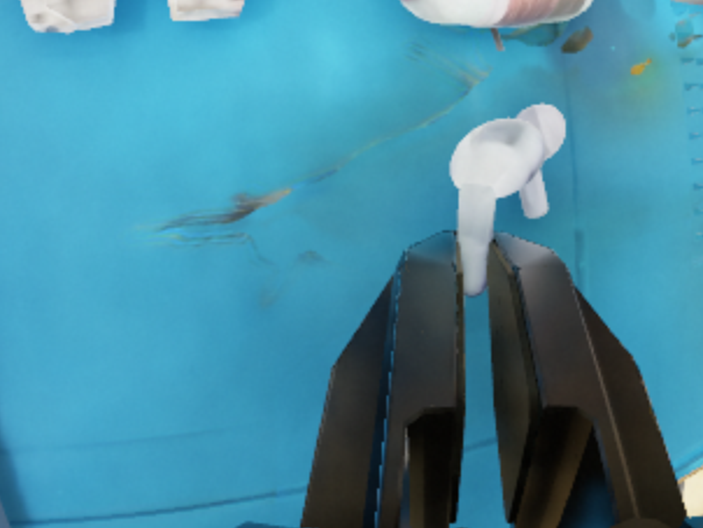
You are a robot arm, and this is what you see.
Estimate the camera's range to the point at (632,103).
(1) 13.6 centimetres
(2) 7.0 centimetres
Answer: (1) 13.6 centimetres
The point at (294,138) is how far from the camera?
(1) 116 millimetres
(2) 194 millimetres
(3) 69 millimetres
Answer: (1) 116 millimetres
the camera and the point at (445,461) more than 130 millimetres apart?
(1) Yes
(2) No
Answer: (2) No
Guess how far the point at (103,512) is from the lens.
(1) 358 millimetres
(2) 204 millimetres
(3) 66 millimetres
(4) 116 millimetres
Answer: (4) 116 millimetres
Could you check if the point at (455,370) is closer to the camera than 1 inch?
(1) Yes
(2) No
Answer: (2) No
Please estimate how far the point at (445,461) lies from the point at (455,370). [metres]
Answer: 0.011 metres
